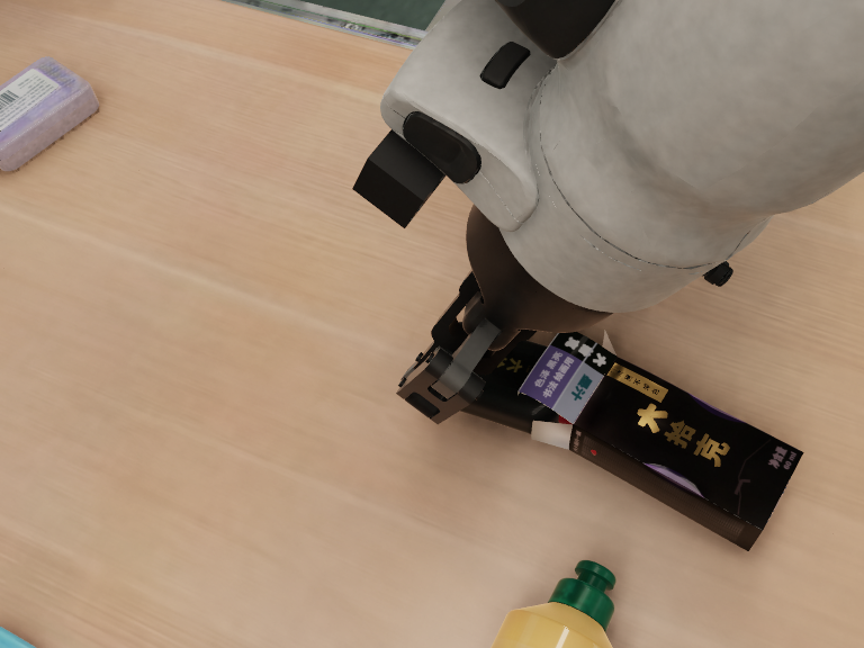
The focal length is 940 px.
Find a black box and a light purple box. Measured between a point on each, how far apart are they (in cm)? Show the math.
Black box: pixel (635, 444), depth ≈ 49.3 cm
Light purple box: pixel (41, 109), depth ≈ 67.2 cm
Gap across the image ≈ 44.1 cm
Depth gap = 67.2 - 49.3 = 17.9 cm
Distance = sqrt(gap across the image^2 + depth gap^2) = sqrt(44.1^2 + 17.9^2) = 47.6 cm
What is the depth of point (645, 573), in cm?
48.9
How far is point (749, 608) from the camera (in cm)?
47.6
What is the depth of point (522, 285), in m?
0.359
